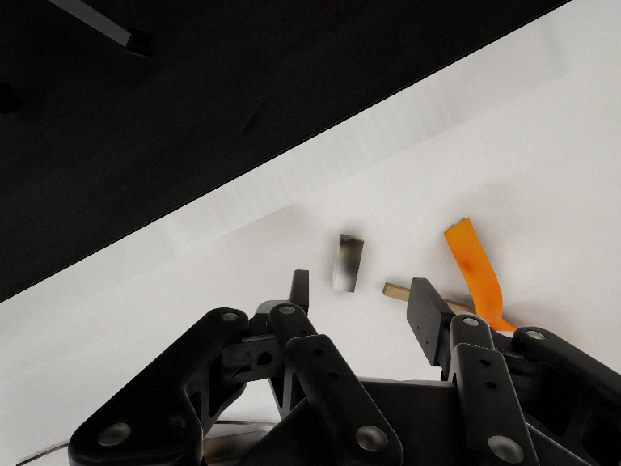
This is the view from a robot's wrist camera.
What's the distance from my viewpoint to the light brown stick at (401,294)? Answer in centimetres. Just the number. 21.8
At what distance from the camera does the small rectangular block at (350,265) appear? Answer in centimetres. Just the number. 20.9
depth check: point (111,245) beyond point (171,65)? No.
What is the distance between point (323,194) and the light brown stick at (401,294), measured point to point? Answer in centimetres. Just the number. 7.9
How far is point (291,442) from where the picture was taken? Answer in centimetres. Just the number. 7.1
